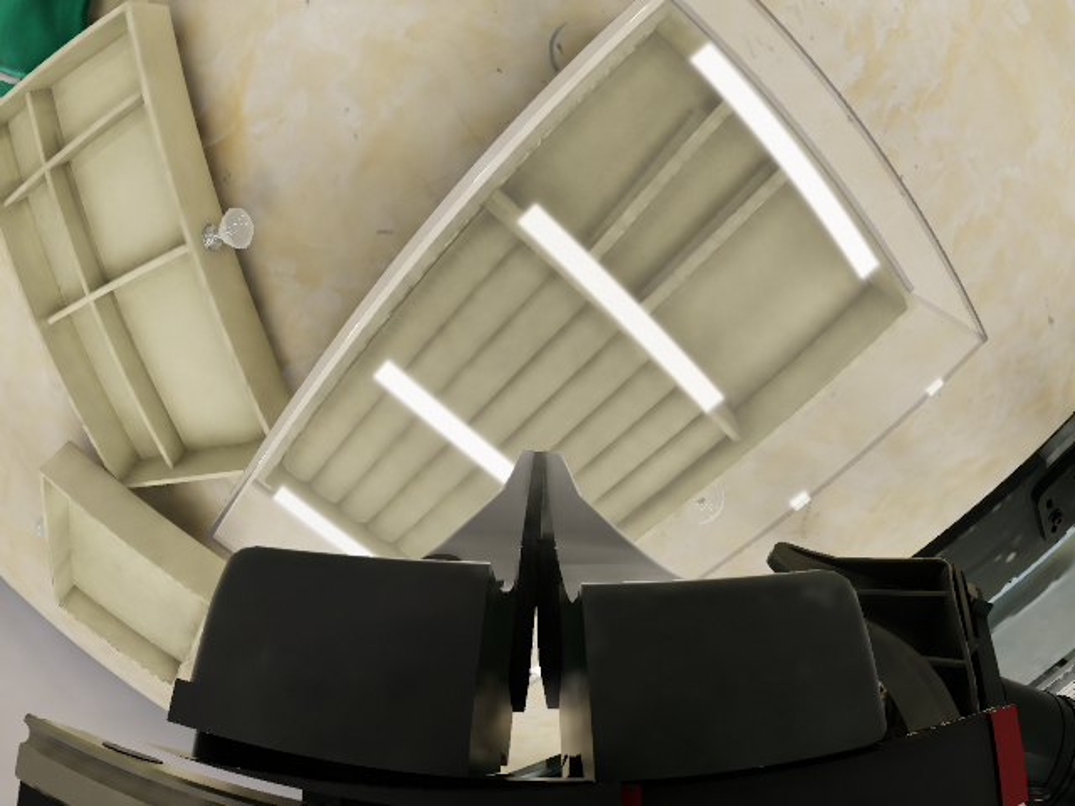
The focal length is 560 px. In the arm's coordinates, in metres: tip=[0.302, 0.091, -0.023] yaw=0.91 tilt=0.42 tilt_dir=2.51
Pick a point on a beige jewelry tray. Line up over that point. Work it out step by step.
Beige jewelry tray: pixel (143, 585)
Going straight down, the gripper lands at: (540, 427)
Error right in the picture ~ -0.292 m
Error up in the picture ~ -0.190 m
Picture right, in the arm's axes = (cos(yaw), sin(yaw)) = (cos(0.91), sin(0.91)) = (0.614, 0.790)
Picture up, in the arm's axes = (-sin(yaw), cos(yaw)) = (-0.790, 0.614)
Move = error right * picture right + error up * picture up = -0.292 * (0.614, 0.790) + (-0.190) * (-0.790, 0.614) = (-0.029, -0.347) m
New position = tip + move = (0.302, 0.091) + (-0.029, -0.347) = (0.273, -0.256) m
Distance to move = sqrt((-0.029)**2 + (-0.347)**2) = 0.348 m
Lined up already (within 0.02 m)? 0.348 >= 0.02, so no
